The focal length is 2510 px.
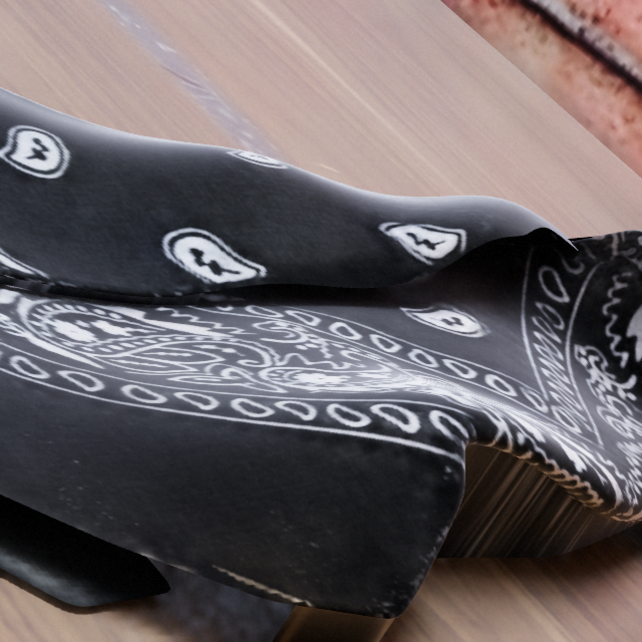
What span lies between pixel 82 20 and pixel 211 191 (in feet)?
0.54

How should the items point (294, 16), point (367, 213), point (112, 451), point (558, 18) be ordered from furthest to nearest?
point (558, 18), point (294, 16), point (367, 213), point (112, 451)

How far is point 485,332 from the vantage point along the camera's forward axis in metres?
0.61

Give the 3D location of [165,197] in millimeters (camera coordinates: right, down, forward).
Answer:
(-36, -28, 576)

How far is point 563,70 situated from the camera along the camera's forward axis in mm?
992

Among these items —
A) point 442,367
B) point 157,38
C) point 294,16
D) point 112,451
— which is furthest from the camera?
point 294,16

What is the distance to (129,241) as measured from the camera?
562 millimetres

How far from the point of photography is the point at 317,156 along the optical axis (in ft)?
2.44

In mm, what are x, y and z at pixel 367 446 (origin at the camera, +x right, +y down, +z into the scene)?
(9, 24, 484)

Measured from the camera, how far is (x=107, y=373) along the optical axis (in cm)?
49.3

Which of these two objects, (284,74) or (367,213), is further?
(284,74)

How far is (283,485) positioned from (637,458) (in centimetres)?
15.3

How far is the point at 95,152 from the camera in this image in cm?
57.8

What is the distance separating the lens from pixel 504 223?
2.074 feet

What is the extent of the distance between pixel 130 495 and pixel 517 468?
0.11 m

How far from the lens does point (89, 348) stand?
510 mm

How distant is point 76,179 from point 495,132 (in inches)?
13.70

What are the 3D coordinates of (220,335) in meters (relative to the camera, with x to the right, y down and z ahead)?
(-0.022, 0.003, 0.545)

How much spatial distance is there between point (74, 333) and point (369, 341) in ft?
0.28

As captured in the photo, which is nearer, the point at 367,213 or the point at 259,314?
the point at 259,314

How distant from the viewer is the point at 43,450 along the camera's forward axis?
0.45 m

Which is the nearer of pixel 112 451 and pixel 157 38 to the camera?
pixel 112 451

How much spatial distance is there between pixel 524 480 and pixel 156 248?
99mm
